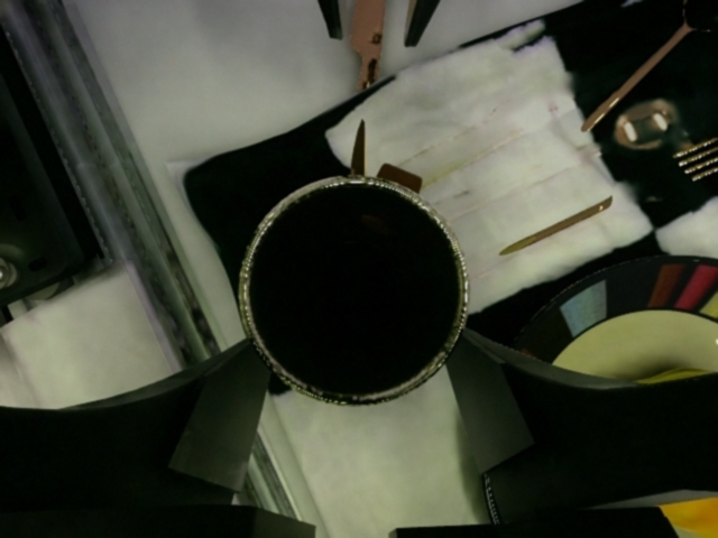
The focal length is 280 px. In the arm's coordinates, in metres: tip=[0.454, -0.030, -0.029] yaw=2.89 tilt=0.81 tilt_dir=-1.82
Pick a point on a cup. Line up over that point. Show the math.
Cup: pixel (284, 250)
Where the gripper would land: (355, 311)
Offset right in the image ≈ -0.027 m
Offset up in the image ≈ 0.034 m
Image right, in the arm's axes = (cos(yaw), sin(yaw)) = (cos(2.89), sin(2.89)) = (-0.969, 0.249)
Image up, in the arm's axes = (-sin(yaw), cos(yaw)) = (-0.249, -0.969)
Move = offset right · image right + offset up · image up = -0.027 · (-0.969, 0.249) + 0.034 · (-0.249, -0.969) = (0.018, -0.040) m
Goal = tip + move = (0.454, -0.030) + (0.018, -0.040) = (0.472, -0.070) m
Length of the move = √(0.018² + (-0.040)²) = 0.044 m
Lined up already (within 0.02 m)? 0.044 ≥ 0.02, so no
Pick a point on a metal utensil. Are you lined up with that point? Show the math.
Metal utensil: pixel (562, 225)
Where the gripper would land: (355, 311)
Offset right in the image ≈ 0.132 m
Offset up in the image ≈ 0.047 m
Image right, in the arm's axes = (cos(yaw), sin(yaw)) = (cos(2.89), sin(2.89)) = (-0.969, 0.249)
Image up, in the arm's axes = (-sin(yaw), cos(yaw)) = (-0.249, -0.969)
Move = offset right · image right + offset up · image up = 0.132 · (-0.969, 0.249) + 0.047 · (-0.249, -0.969) = (-0.140, -0.013) m
Goal = tip + move = (0.454, -0.030) + (-0.140, -0.013) = (0.314, -0.043) m
Length of the move = √((-0.140)² + (-0.013)²) = 0.141 m
Lined up (within 0.02 m)? 0.141 ≥ 0.02, so no
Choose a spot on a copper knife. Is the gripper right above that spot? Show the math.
Copper knife: pixel (365, 25)
Where the gripper would land: (355, 311)
Offset right in the image ≈ 0.015 m
Offset up in the image ≈ 0.184 m
Image right, in the arm's axes = (cos(yaw), sin(yaw)) = (cos(2.89), sin(2.89)) = (-0.969, 0.249)
Image up, in the arm's axes = (-sin(yaw), cos(yaw)) = (-0.249, -0.969)
Move = offset right · image right + offset up · image up = 0.015 · (-0.969, 0.249) + 0.184 · (-0.249, -0.969) = (-0.060, -0.175) m
Goal = tip + move = (0.454, -0.030) + (-0.060, -0.175) = (0.394, -0.205) m
Length of the move = √((-0.060)² + (-0.175)²) = 0.185 m
Lined up (within 0.02 m)? 0.185 ≥ 0.02, so no
